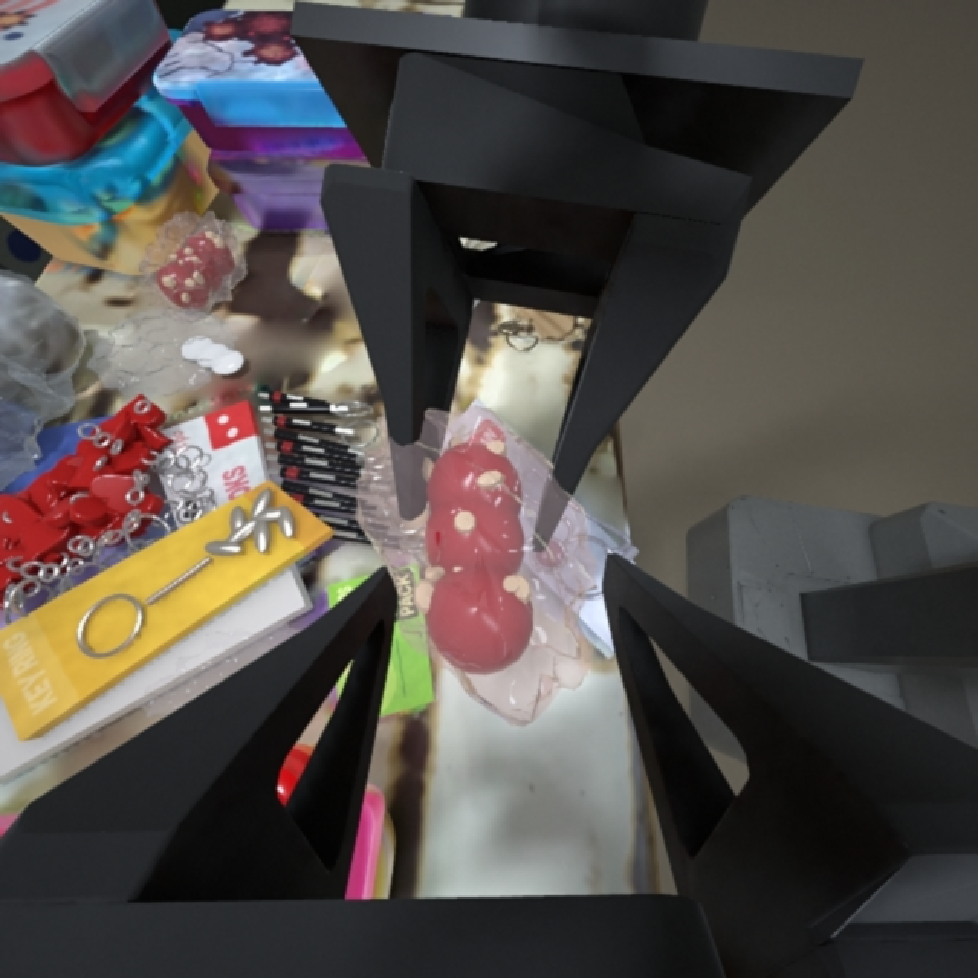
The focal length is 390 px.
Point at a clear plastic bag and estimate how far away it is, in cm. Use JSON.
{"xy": [459, 537], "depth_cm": 8.9}
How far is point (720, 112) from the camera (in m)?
0.07
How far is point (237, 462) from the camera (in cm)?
25.0
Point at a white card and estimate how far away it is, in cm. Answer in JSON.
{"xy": [288, 589], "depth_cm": 21.5}
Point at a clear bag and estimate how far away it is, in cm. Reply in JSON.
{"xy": [174, 353], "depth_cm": 27.4}
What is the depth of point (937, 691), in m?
0.62
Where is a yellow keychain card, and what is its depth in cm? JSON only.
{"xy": [127, 608], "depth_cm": 20.3}
